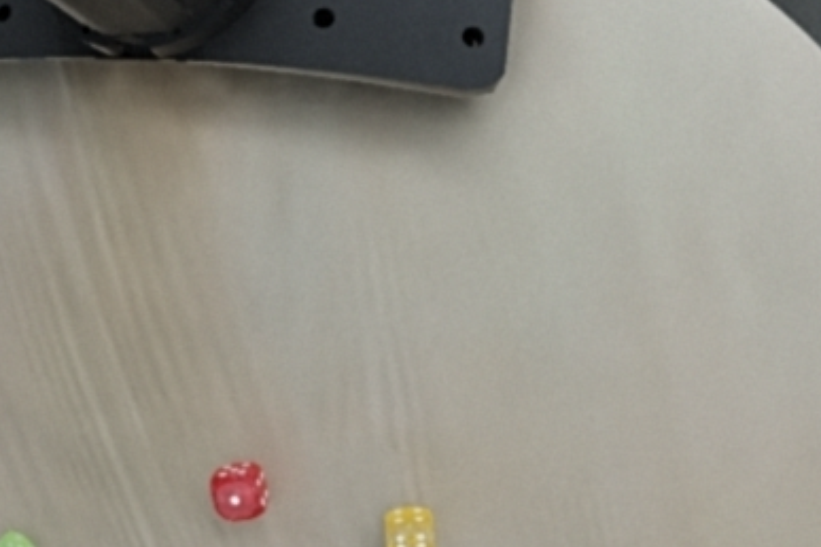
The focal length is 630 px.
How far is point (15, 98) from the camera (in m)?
0.17
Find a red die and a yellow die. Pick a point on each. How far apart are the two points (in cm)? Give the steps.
Red die: pixel (232, 490), depth ≈ 17.1 cm
Yellow die: pixel (412, 537), depth ≈ 17.3 cm
Offset across the image ≈ 5.3 cm
Depth offset = 17.3 - 17.1 = 0.2 cm
Total distance = √(offset across the image² + depth offset²) = √(5.3² + 0.2²) = 5.3 cm
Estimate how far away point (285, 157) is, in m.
0.17
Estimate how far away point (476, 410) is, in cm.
18.3
